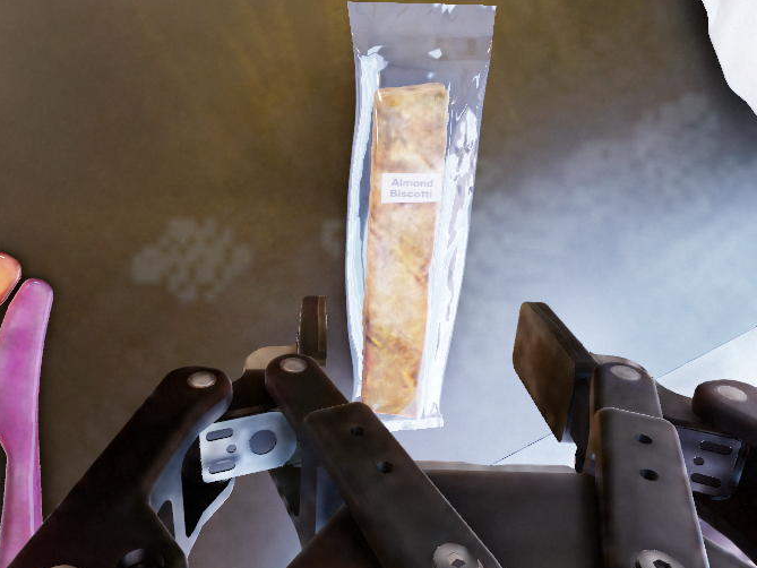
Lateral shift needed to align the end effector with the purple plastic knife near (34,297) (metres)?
I'd say 0.144 m left.

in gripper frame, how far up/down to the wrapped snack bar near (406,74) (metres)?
Move 0.068 m up.

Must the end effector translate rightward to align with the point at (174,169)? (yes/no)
No

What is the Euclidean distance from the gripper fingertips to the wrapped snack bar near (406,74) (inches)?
roughly 3.1 in

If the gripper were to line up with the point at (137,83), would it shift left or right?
I'd say left.

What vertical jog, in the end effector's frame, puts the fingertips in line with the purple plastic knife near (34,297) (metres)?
The gripper should go 0.017 m down.

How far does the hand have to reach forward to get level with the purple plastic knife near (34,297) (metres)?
0.054 m in the pointing direction.

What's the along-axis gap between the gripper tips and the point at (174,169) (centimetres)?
5.8 cm ahead.

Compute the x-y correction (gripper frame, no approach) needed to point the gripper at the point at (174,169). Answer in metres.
You'd move 0.084 m left and 0.034 m up.

